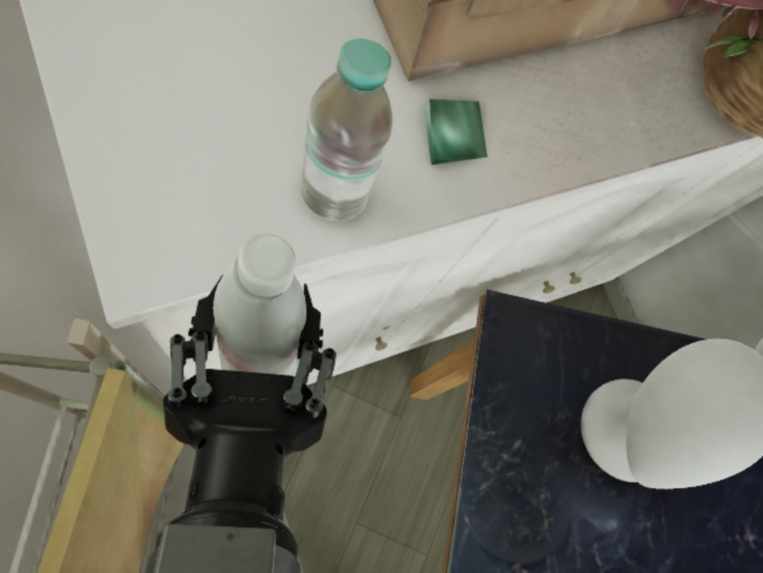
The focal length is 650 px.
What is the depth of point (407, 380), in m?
1.769
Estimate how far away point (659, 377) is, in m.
0.870
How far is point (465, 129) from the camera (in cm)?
66.3
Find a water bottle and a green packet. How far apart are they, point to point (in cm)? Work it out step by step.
Water bottle: pixel (333, 170), depth: about 52.4 cm
Green packet: pixel (451, 141), depth: about 65.5 cm
Offset across the image: about 12.1 cm
Depth offset = 65.5 - 52.4 = 13.1 cm
Straight-line distance = sqrt(offset across the image^2 + depth offset^2) = sqrt(12.1^2 + 13.1^2) = 17.8 cm
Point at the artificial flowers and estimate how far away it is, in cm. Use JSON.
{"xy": [737, 45], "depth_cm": 64.7}
